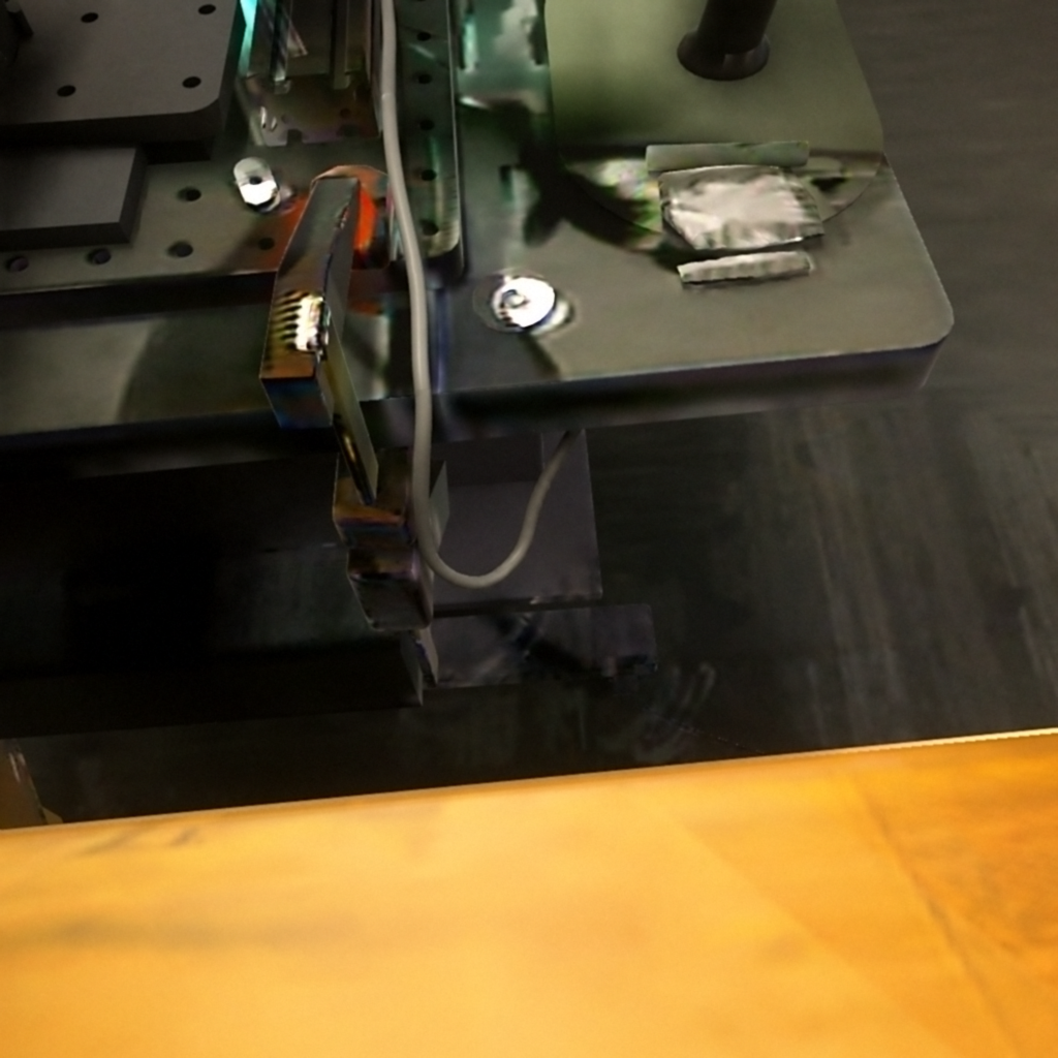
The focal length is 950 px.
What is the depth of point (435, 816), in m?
0.141
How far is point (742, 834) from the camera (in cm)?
13.8
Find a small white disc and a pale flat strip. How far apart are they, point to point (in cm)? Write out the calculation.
Small white disc: at (501, 316), depth ≈ 28.9 cm
Pale flat strip: at (780, 260), depth ≈ 29.2 cm
Difference across the image ≈ 8.7 cm
Depth difference = 29.2 - 28.9 = 0.3 cm
Distance = √(difference across the image² + depth difference²) = √(8.7² + 0.3²) = 8.7 cm
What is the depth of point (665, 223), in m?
0.307
